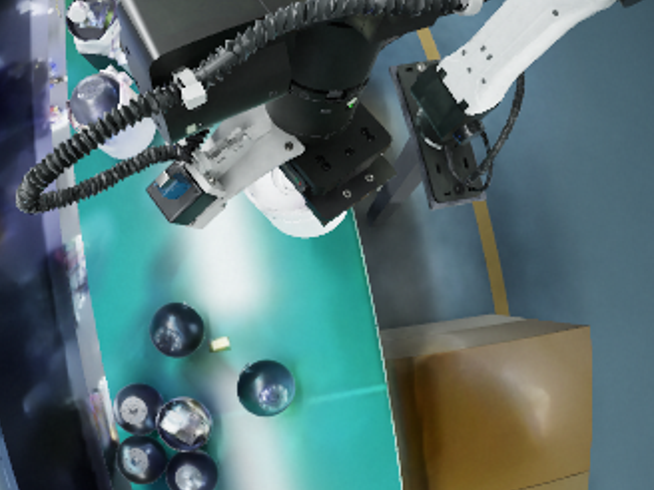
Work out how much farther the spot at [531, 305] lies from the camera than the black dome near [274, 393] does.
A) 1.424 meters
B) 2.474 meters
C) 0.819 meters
C

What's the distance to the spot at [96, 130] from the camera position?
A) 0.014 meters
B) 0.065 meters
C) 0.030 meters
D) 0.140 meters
D

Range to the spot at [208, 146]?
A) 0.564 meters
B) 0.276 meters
B

